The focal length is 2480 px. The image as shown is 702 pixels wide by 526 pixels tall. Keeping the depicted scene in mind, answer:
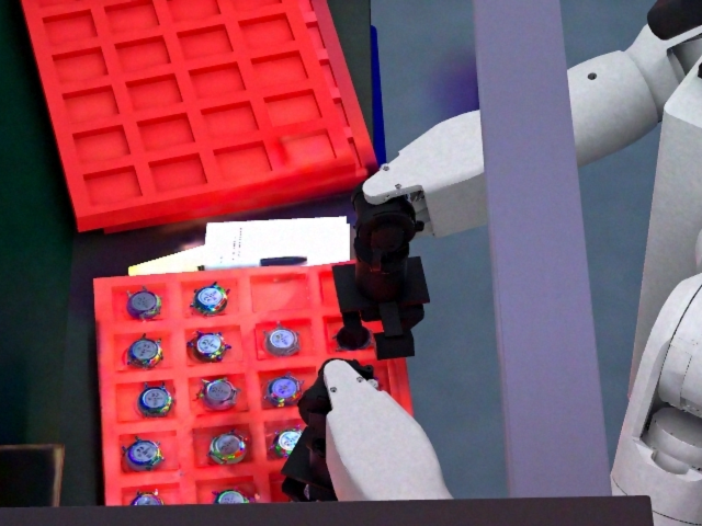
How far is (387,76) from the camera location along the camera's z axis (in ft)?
14.761

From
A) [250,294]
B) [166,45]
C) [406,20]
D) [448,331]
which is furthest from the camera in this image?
[406,20]

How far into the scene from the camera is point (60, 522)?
1.215 m

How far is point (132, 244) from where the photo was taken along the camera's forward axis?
3.198 m

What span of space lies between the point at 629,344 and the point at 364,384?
1638 mm

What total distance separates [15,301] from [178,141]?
0.309 metres

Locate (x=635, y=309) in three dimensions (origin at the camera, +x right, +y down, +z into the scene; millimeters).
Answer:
(474, 78, 4135)

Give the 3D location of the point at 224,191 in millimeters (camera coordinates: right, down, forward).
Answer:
(-163, -92, 3187)

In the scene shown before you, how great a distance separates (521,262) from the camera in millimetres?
1362

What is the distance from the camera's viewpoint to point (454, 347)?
4.084m

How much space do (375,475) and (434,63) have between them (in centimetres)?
216.3

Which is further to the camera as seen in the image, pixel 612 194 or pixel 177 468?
pixel 612 194

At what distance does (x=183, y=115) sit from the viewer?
129.06 inches

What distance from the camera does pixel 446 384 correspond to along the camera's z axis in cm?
403.5

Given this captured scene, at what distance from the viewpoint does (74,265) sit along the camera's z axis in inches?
125.01

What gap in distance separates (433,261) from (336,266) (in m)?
1.400

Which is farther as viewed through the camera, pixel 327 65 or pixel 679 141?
pixel 327 65

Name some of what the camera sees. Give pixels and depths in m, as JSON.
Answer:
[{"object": "silver watch", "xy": [230, 395], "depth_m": 2.931}]
